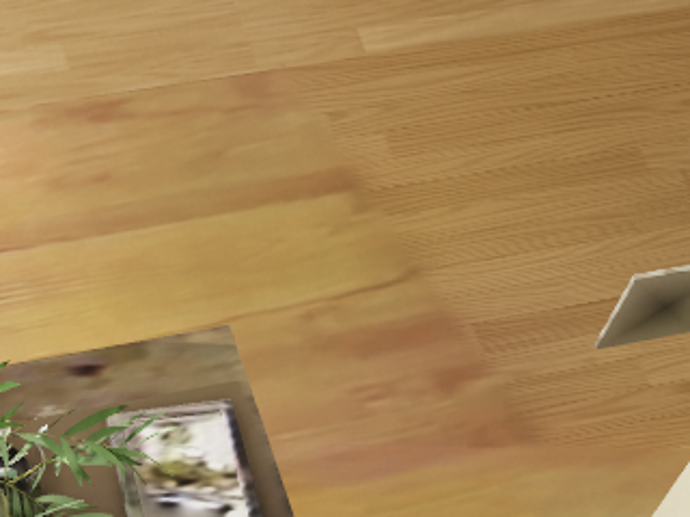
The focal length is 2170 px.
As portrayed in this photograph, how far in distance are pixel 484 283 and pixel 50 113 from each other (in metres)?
0.784

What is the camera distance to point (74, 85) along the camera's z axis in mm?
3691

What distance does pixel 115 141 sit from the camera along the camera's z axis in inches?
143.44

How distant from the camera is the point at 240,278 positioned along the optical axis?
354.2 centimetres

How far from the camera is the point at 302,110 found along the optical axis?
375.4cm

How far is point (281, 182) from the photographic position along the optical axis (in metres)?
3.664

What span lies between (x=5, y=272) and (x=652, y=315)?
1.658 m

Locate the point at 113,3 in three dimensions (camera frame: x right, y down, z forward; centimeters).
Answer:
(-40.9, -45.1, 380.4)

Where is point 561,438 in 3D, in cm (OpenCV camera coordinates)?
(34.5, 28.8, 349.6)

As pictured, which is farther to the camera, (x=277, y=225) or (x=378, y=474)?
(x=277, y=225)

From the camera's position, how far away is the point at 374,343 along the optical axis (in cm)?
352.5

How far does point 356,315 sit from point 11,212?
0.590 metres

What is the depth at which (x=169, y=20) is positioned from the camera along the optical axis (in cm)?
380.7

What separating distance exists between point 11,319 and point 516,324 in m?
0.830

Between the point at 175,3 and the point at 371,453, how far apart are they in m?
0.932

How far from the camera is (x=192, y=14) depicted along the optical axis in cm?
382.5

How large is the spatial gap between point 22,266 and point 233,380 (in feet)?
3.356

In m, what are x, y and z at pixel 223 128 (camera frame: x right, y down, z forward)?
(-0.208, -0.223, 3.701)

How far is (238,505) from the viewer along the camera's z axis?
2437 mm
